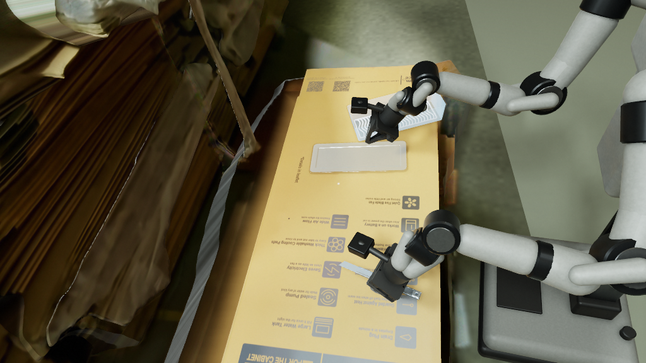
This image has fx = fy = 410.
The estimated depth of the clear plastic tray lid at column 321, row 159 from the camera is 1.24 meters.
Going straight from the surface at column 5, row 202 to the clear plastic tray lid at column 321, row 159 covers 0.92 meters.
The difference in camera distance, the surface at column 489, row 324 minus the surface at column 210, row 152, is -0.99 meters.
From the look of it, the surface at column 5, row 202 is 1.18 meters from the camera.
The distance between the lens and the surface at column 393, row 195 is 1.12 meters.
